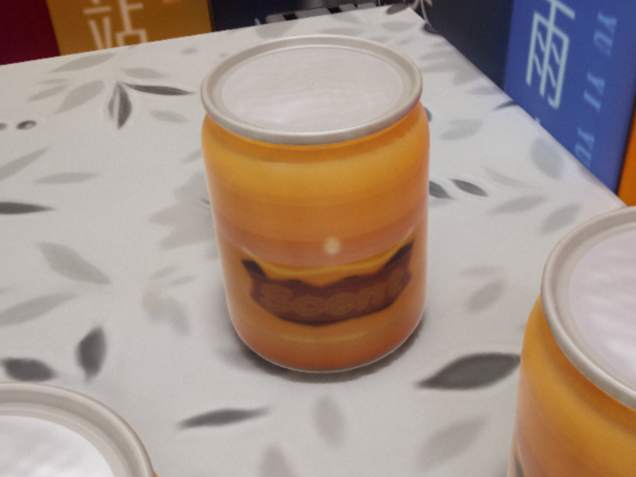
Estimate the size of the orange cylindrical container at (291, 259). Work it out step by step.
True span ≈ 10.3 cm
Edge pixels: (315, 34), (315, 372)
Apparent span = 372 - 34 = 338 px
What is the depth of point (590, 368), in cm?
14.1
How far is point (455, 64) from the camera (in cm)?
43.8
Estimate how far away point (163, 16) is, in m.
0.55
